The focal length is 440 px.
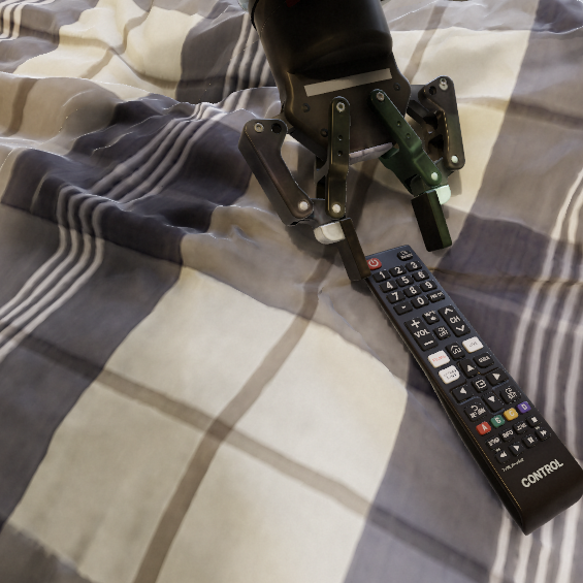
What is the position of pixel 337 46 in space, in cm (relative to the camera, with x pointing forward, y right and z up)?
(23.2, 2.7, 13.0)

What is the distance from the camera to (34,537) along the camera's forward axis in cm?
22.4

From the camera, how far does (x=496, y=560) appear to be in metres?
0.197

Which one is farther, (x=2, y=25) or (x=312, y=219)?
(x=2, y=25)

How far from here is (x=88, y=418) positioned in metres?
0.240

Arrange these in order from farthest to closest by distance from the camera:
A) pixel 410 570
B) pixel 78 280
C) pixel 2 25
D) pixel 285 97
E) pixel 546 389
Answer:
pixel 2 25 > pixel 78 280 > pixel 285 97 > pixel 546 389 > pixel 410 570

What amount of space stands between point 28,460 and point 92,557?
6.2 cm

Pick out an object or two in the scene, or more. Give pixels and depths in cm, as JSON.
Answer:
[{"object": "black remote control", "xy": [501, 411], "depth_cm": 21.0}]

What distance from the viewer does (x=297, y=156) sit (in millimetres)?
312

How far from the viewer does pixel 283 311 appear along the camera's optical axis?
0.919ft

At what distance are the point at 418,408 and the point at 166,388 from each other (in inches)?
5.30

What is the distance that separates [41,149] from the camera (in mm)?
381

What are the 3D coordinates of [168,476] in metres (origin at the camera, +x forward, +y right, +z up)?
(0.216, -0.055, -0.087)

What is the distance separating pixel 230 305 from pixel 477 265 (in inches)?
6.21

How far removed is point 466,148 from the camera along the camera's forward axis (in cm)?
30.0

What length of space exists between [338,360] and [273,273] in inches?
2.82

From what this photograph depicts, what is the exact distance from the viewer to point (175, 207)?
0.313 meters

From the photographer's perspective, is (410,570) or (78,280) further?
(78,280)
